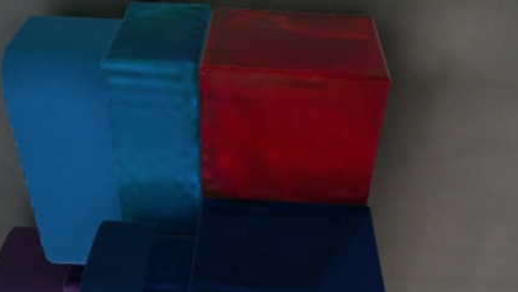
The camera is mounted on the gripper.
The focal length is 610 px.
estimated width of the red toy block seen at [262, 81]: 37 millimeters
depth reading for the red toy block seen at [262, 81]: 118 millimeters
